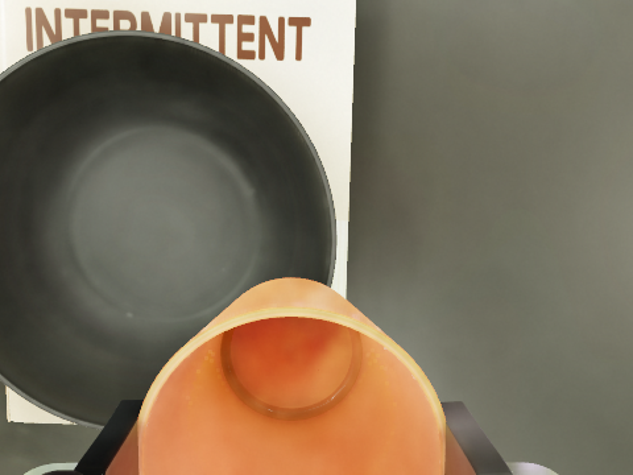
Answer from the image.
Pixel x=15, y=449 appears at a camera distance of 15 in.
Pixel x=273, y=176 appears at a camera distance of 12 in.
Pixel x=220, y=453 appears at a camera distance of 8 in.
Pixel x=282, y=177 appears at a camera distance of 12 in.
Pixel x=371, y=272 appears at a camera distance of 15 in.
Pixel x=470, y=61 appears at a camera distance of 14 in.
